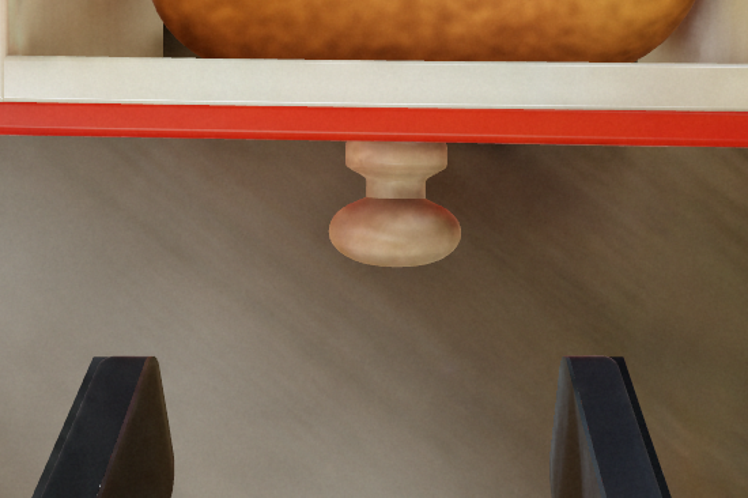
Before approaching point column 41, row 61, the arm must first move 4.2 centimeters to the left and 3.9 centimeters up.
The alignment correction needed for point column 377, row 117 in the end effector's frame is 0.2 centimeters to the right and 3.2 centimeters up.
